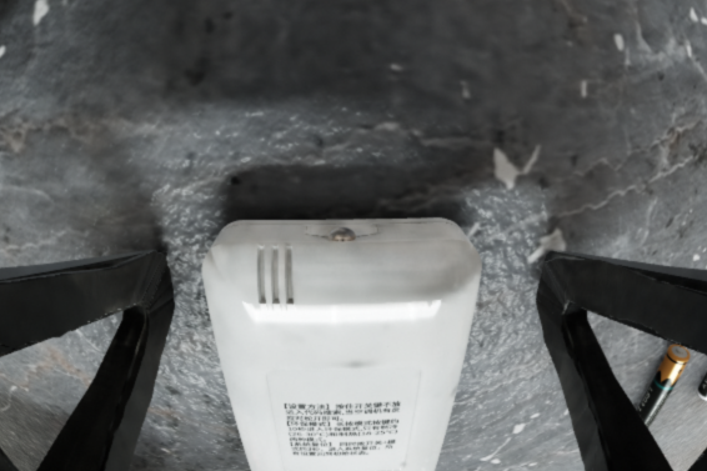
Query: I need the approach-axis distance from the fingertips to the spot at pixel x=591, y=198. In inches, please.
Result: About 0.3 in, forward only.
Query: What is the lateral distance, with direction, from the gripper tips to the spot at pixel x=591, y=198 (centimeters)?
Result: My estimate is 5.8 cm right.
